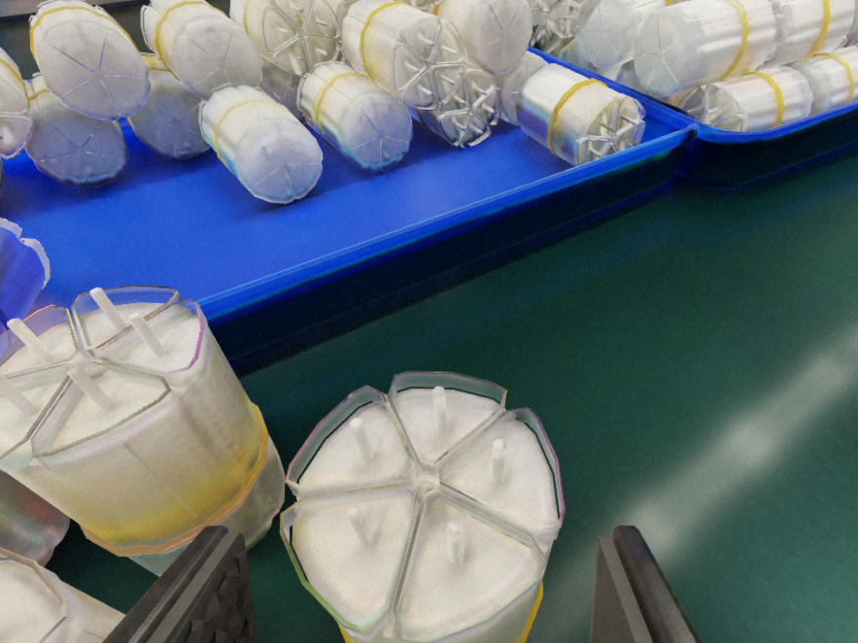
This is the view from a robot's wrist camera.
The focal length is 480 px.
Is pixel (134, 498) less than 10 cm away from the gripper tips or not? Answer: Yes.
Along the approach axis, how far is pixel (436, 176) ahead of the jaws, in centimetres? Answer: 19.4 cm.
Forward gap along the gripper's axis between gripper tips and pixel (105, 26), in centimetres? Answer: 16.4 cm.
For the tool to point directly at pixel (105, 26), does it move up or down in the camera picture? Answer: Up.
